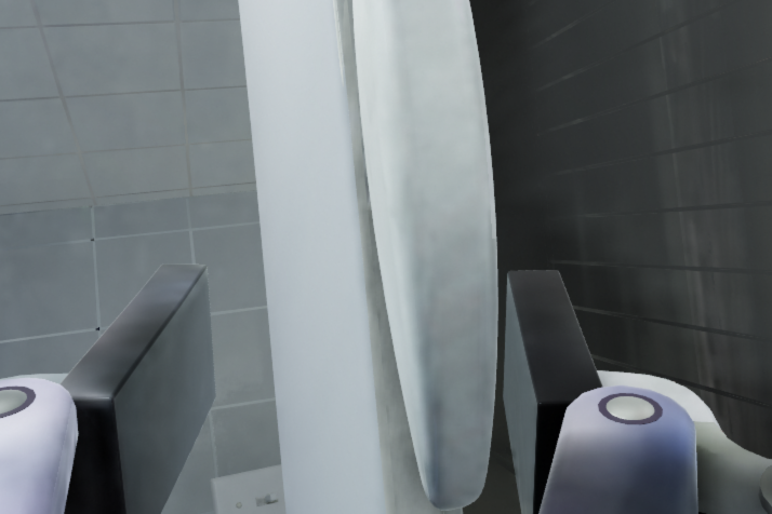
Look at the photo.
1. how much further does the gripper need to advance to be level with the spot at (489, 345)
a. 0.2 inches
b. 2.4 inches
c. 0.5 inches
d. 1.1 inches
d
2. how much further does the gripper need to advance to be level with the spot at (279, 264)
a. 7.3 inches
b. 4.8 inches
a
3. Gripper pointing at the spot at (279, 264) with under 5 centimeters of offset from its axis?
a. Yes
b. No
b
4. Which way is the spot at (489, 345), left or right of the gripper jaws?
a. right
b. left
a
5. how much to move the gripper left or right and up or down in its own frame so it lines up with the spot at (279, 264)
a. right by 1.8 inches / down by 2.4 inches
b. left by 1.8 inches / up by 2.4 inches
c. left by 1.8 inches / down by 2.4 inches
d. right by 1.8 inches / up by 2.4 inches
c
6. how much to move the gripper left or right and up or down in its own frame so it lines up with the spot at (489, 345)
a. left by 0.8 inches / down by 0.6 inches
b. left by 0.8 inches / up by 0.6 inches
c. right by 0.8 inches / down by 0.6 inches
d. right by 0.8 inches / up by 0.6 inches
c
